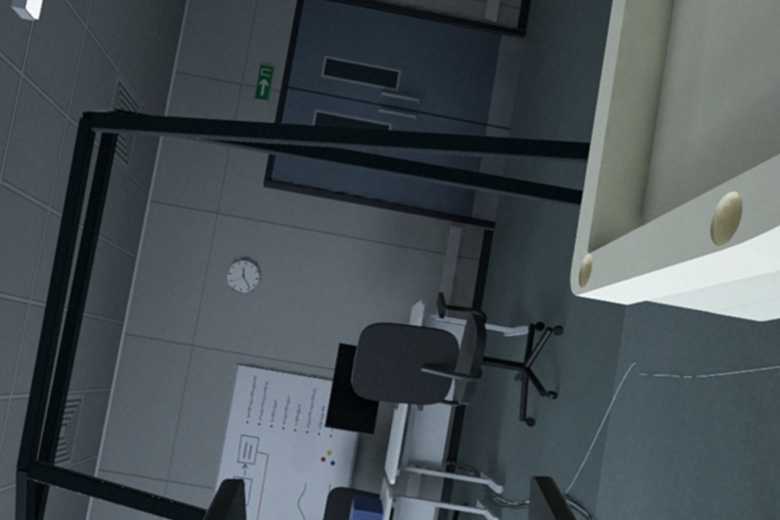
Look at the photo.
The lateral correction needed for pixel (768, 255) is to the right.
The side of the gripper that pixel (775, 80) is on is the right.
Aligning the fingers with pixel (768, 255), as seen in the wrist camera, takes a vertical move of 6.8 cm up.
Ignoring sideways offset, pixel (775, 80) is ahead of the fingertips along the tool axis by 9.5 cm.
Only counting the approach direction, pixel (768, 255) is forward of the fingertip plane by 3.8 cm.
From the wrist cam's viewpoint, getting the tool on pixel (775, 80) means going up.
